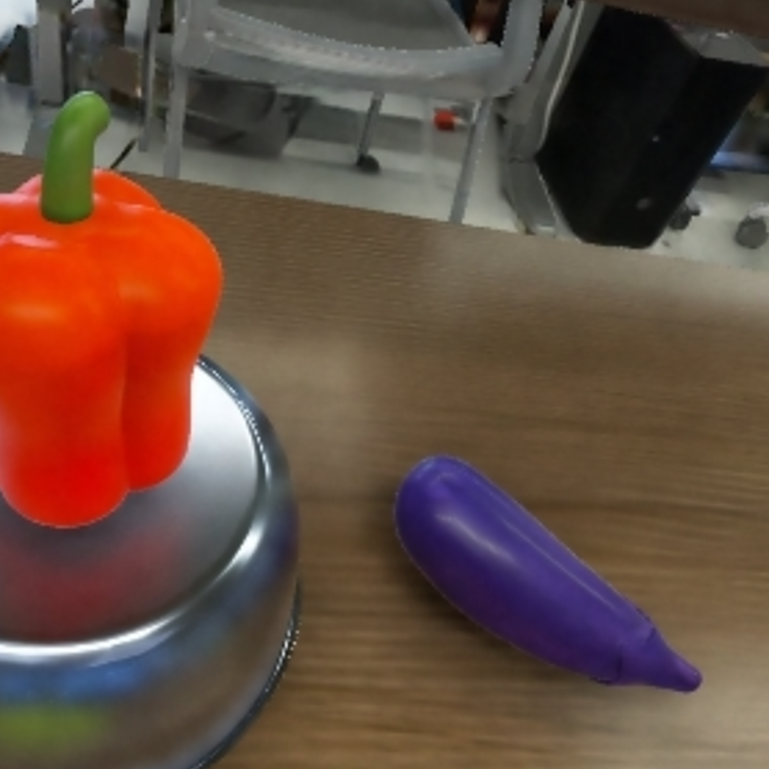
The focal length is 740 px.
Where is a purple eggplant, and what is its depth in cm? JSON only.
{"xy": [515, 582], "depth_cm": 18.2}
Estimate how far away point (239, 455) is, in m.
0.16
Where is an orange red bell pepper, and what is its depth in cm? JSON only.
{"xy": [109, 316], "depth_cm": 10.8}
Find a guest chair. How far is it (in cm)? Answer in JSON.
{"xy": [286, 15], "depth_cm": 114.0}
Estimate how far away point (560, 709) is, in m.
0.19
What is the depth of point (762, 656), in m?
0.21
